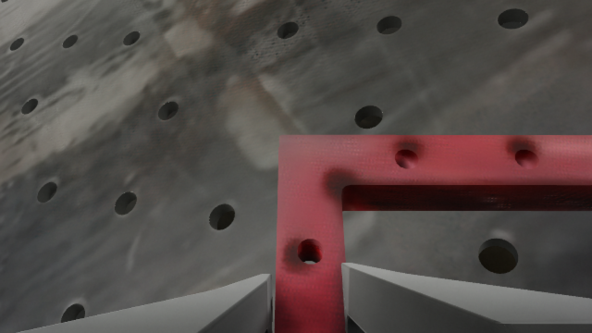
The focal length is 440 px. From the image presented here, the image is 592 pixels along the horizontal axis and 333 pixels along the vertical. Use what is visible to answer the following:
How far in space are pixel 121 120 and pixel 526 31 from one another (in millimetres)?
266

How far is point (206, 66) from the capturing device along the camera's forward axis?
0.317 m

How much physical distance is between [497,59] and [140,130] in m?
0.229

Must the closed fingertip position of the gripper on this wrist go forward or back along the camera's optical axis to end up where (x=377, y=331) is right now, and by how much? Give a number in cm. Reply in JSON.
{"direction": "back", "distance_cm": 4.2}

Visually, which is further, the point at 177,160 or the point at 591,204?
the point at 177,160

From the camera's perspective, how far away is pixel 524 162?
4.83 inches

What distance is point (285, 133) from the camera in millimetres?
263

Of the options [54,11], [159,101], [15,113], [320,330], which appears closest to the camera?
[320,330]

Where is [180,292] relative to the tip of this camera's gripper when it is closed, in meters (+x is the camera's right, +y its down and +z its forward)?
(-0.063, 0.036, 0.128)

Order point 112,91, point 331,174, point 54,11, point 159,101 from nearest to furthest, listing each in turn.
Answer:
point 331,174
point 159,101
point 112,91
point 54,11

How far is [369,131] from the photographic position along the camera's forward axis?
245 mm

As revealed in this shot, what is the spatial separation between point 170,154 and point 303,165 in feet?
0.617

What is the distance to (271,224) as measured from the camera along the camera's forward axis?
0.236 m

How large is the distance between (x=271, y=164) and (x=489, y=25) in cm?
14.9

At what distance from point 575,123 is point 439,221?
8.0 cm

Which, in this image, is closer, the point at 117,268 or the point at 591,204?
the point at 591,204

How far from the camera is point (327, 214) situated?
108 millimetres

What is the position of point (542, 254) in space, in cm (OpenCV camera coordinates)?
(10.4, 3.7, 18.7)

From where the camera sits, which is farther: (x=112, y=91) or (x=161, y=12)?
(x=161, y=12)

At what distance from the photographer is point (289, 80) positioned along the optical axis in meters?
0.284

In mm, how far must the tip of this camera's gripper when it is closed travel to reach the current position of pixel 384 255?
111

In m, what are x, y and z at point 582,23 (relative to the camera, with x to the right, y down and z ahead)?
(0.153, -0.076, 0.236)

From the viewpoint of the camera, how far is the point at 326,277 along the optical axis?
0.099 meters

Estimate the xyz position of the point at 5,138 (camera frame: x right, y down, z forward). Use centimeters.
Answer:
(-23.1, -2.2, 35.1)

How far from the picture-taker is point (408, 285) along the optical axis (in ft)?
0.175

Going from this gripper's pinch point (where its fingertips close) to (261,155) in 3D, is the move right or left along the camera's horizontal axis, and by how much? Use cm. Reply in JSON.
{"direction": "left", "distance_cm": 2.3}

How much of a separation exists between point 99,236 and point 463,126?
220 millimetres
